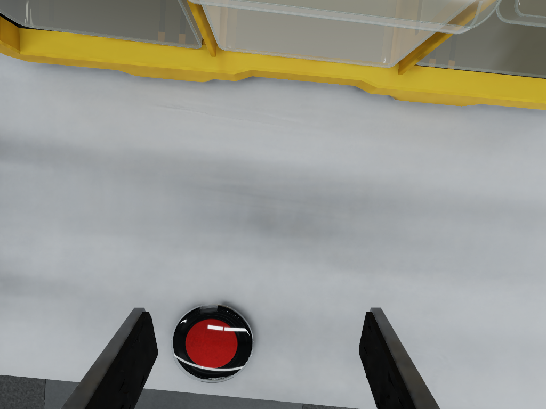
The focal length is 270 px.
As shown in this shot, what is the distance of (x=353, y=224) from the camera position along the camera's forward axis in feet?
0.671

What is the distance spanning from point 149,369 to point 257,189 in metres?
0.128

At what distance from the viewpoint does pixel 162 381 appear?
0.691 feet

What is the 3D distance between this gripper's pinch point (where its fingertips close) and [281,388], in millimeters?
142

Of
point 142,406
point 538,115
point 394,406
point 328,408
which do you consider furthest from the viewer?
point 328,408

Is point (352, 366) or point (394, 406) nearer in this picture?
point (394, 406)

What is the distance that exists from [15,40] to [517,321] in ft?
1.328

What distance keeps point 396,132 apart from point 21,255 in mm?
296

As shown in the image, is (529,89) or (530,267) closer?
(529,89)

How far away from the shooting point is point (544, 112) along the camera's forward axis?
0.658 feet

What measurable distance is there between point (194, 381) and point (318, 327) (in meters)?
0.107

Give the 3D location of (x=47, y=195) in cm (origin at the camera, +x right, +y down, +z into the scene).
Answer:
(-16.7, -0.6, 19.7)

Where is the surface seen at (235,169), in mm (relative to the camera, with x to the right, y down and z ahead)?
(-28, -26, 199)

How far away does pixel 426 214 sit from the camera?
0.673 ft

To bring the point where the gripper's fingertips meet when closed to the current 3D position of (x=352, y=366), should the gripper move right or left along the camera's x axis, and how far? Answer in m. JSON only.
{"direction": "right", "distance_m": 0.070}

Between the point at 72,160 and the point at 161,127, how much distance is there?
70mm

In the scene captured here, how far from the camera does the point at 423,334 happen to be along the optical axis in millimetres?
213

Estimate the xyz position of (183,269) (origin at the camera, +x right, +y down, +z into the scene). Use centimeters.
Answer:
(-6.8, 5.0, 20.4)

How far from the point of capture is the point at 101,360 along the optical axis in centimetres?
8.4

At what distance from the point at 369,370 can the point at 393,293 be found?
0.407 feet

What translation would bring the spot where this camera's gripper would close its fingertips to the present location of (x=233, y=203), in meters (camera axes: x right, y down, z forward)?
(-0.024, -0.053, 0.092)

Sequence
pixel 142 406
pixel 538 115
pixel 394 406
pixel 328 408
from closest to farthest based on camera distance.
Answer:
pixel 394 406 < pixel 538 115 < pixel 142 406 < pixel 328 408

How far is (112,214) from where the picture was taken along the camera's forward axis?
19.9 cm

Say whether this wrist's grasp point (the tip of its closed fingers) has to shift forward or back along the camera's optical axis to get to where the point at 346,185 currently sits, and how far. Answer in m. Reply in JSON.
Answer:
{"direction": "forward", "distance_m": 0.093}

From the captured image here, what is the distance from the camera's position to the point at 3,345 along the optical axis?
205 mm

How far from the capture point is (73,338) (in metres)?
0.206

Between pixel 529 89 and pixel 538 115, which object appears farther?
pixel 538 115
